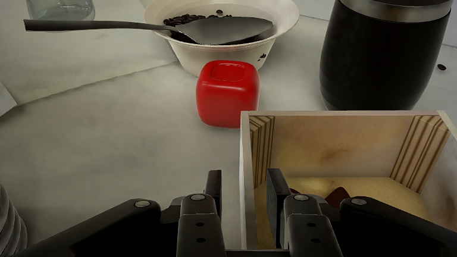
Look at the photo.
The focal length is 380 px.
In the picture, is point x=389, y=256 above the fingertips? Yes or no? No.
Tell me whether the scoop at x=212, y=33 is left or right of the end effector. Looks like left.
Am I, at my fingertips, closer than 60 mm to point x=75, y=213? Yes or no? No
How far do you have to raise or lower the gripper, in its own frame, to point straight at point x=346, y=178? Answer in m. Move 0.024 m down.
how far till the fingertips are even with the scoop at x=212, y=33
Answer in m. It's 0.219 m.
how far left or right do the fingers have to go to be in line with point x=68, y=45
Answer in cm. 18.8 cm left, roughly.
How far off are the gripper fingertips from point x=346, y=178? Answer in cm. Around 12.2 cm, I'd say.
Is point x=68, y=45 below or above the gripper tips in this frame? In the frame, point x=68, y=45 is above the gripper tips.
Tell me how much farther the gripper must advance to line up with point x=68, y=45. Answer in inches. Roughly 10.6 in.
